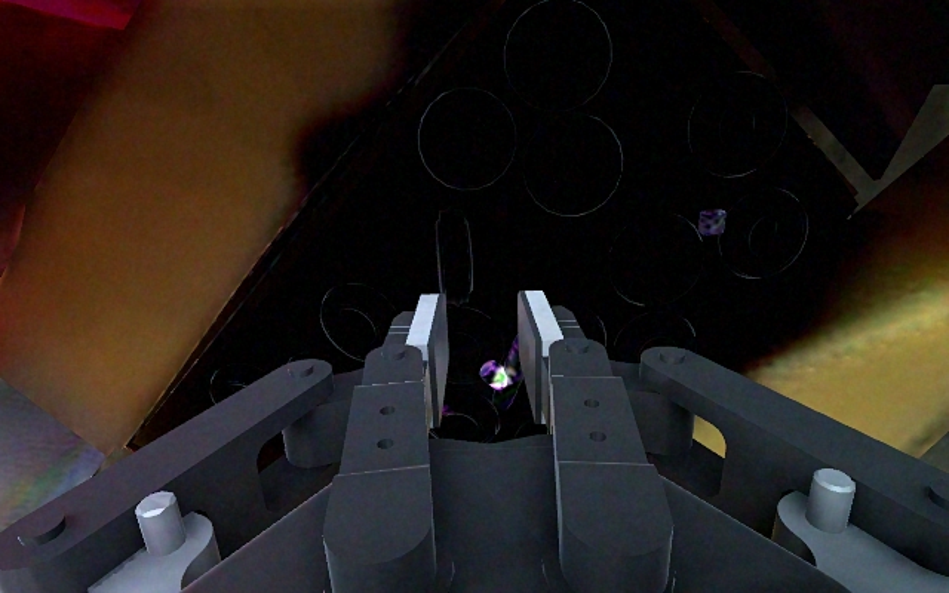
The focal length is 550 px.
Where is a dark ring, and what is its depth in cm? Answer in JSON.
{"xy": [540, 147], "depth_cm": 27.5}
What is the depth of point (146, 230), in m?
0.331
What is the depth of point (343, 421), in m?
0.111
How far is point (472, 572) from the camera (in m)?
0.064
